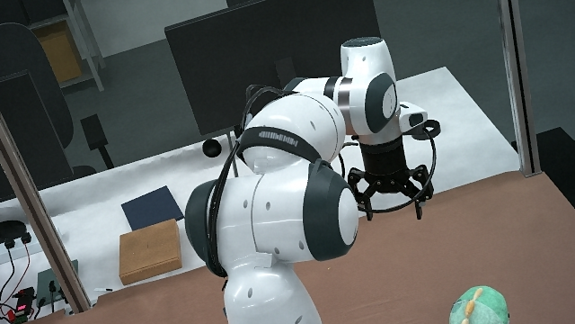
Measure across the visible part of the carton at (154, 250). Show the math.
True span: about 16.8 cm
Edge pixels: (119, 261), (180, 242)
Span in the image = sqrt((180 - 119)^2 + (261 - 242)^2) = 64 px
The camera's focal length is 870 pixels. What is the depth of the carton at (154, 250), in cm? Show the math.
Depth = focal length * true span / span in the image = 870 * 16.8 / 64 = 228.4 cm
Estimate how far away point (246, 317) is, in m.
1.005
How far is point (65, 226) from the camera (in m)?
2.630
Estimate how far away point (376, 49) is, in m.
1.415
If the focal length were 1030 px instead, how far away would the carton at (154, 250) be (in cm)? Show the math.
Depth = focal length * true span / span in the image = 1030 * 16.8 / 64 = 270.4 cm
